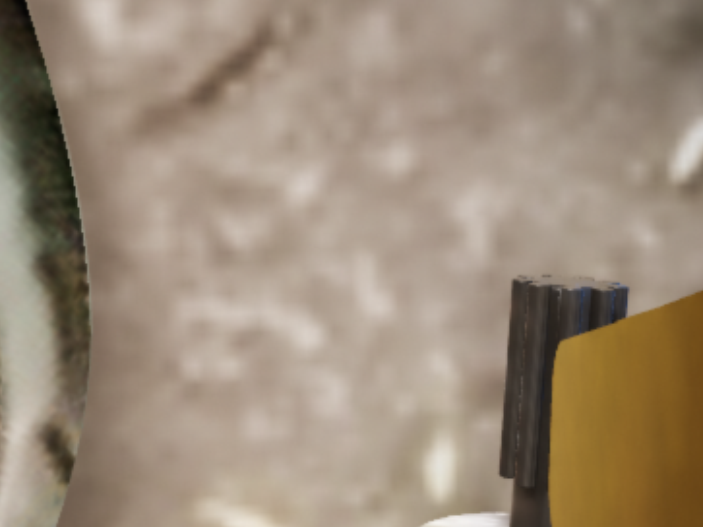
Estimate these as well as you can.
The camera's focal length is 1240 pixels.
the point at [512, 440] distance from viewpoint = 12.4 cm
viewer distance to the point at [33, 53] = 13.2 cm
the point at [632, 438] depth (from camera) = 7.1 cm
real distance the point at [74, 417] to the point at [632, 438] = 8.1 cm
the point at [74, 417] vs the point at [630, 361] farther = the point at [74, 417]
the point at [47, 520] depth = 13.8 cm
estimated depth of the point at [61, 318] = 13.4 cm
